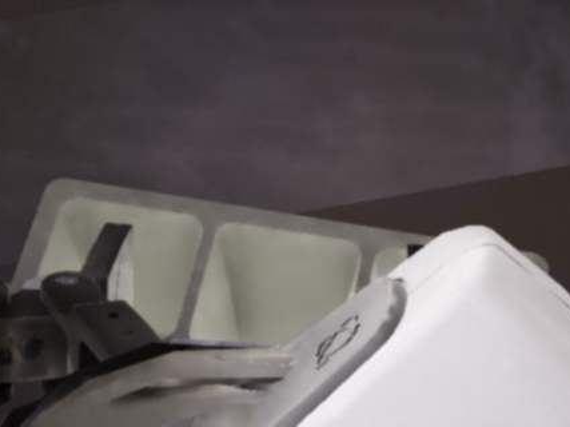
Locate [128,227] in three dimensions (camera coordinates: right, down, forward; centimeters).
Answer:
(-3.7, 0.3, 36.9)

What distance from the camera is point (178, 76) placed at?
0.520m

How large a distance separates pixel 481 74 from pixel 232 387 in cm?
35.5

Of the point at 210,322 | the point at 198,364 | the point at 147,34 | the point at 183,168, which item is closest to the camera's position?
the point at 198,364

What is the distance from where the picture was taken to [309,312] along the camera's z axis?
437 millimetres

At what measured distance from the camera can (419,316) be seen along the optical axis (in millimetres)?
162

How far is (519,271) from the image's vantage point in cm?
16.6

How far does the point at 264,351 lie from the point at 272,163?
31.7 centimetres

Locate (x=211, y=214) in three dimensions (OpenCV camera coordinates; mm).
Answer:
(-20, 0, 417)

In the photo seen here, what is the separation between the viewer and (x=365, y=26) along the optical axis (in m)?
0.534

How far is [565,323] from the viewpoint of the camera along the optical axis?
16.5cm

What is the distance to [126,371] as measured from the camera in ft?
0.619

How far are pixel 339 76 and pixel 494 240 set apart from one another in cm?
35.5

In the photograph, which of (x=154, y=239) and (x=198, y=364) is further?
(x=154, y=239)

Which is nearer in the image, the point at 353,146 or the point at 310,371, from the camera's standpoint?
the point at 310,371

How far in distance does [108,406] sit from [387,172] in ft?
1.034

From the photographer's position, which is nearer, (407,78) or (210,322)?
(210,322)

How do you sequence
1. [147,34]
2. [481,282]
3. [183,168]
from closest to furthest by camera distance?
[481,282]
[183,168]
[147,34]

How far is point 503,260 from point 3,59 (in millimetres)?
382

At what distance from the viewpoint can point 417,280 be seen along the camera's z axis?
172mm

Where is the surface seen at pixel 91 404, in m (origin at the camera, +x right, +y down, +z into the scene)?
(-0.024, 0.023, 0.189)

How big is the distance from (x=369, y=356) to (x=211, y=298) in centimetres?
25.4

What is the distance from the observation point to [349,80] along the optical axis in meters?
0.519
